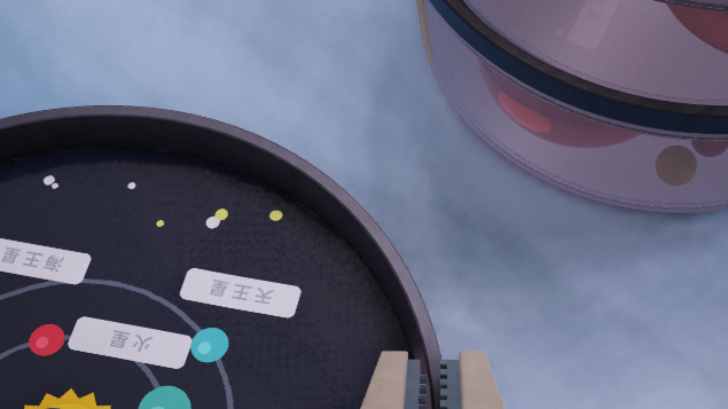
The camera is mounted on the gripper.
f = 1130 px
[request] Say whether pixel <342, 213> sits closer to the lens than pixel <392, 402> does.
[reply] No.
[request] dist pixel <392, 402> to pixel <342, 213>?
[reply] Approx. 52 millimeters.
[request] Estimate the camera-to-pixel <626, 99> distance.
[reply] Approx. 208 millimeters.
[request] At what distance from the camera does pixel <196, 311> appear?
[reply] Approx. 203 millimeters.
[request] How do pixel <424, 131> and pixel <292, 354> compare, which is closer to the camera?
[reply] Pixel <292, 354>.
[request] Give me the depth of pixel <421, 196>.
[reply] Approx. 252 millimeters.
